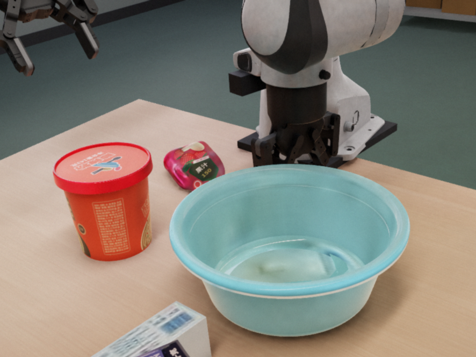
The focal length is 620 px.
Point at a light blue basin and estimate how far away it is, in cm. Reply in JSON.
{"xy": [334, 247], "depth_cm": 72.7}
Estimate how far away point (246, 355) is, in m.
0.589
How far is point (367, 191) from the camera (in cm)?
68.2
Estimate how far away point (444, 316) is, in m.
0.622
